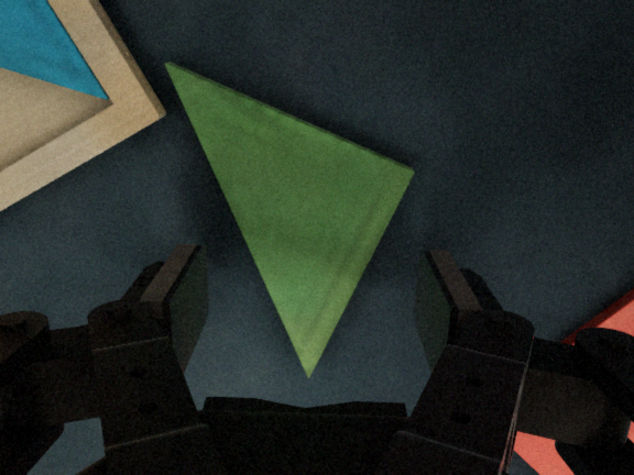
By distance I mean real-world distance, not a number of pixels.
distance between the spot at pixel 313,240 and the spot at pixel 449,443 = 0.095 meters
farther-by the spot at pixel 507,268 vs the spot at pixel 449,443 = 0.097 meters
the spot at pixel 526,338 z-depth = 0.106 meters
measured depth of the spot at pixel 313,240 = 0.161 meters
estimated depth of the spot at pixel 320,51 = 0.149 meters
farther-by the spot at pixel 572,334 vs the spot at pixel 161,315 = 0.054 meters
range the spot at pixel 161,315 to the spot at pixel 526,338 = 0.072 meters
